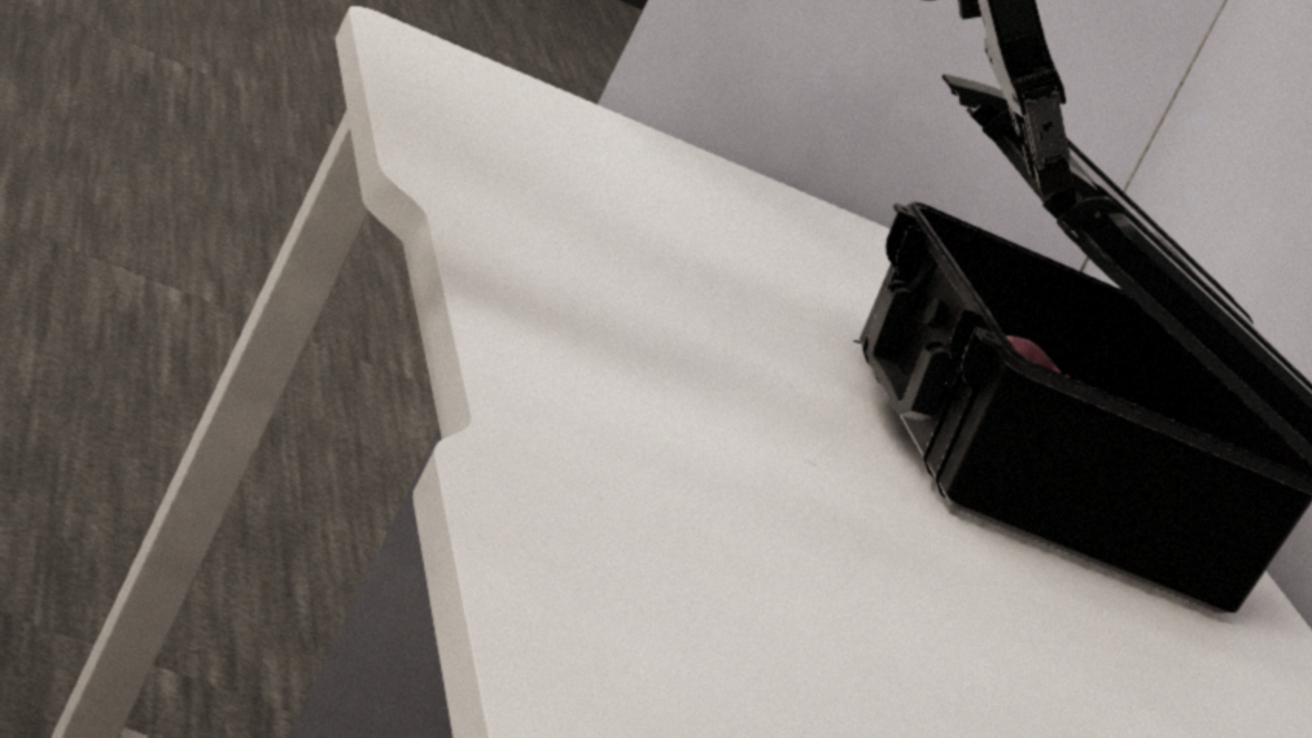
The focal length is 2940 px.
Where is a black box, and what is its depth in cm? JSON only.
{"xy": [1202, 440], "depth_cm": 164.5}
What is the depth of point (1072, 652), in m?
1.524
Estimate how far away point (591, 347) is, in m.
1.622
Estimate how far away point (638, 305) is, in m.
1.740
